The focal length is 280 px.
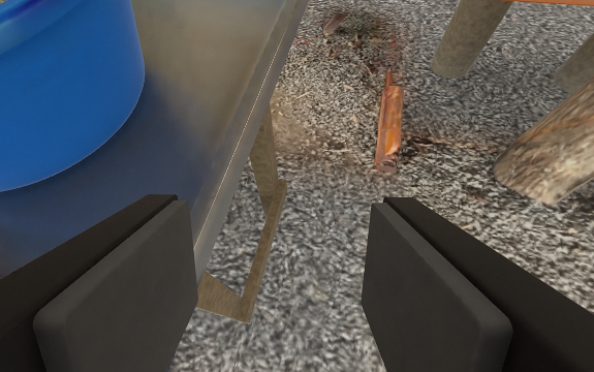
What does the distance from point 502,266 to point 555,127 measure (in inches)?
44.86

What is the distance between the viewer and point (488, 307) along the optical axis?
29mm

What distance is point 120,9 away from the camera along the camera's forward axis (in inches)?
7.96

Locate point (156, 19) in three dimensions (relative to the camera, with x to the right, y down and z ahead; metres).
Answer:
(-0.180, -0.212, 0.346)

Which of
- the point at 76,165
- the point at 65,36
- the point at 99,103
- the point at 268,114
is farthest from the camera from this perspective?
the point at 268,114

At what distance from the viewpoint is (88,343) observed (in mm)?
28

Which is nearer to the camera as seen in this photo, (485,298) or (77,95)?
(485,298)

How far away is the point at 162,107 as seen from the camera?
0.272m

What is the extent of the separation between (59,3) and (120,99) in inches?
3.85

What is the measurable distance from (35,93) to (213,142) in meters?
0.123

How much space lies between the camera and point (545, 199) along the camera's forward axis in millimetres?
1008

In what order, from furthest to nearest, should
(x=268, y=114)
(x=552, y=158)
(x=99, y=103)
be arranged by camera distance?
(x=552, y=158) → (x=268, y=114) → (x=99, y=103)

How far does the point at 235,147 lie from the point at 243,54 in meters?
0.146

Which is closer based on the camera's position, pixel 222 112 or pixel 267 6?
pixel 222 112

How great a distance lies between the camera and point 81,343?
0.027 meters

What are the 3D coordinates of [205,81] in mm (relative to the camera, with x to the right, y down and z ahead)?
(-99, -112, 291)

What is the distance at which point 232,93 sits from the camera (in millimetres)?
282

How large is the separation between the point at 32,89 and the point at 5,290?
0.197 meters

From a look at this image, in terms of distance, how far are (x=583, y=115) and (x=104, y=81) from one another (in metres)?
1.111

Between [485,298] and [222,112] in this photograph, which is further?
[222,112]

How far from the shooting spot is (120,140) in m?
0.252

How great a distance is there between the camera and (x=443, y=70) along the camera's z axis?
135.7 cm

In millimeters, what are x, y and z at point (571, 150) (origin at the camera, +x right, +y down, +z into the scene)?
(801, -104, 853)
